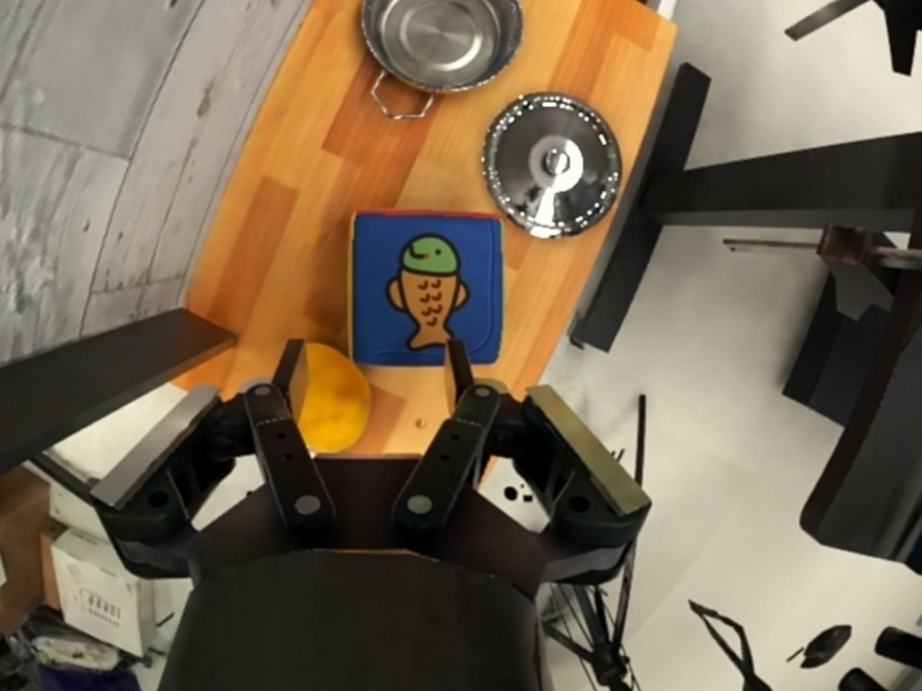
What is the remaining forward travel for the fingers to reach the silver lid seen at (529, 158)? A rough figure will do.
5 inches
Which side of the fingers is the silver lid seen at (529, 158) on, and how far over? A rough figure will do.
Right 4 inches
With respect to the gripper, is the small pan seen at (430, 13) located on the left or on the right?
Right
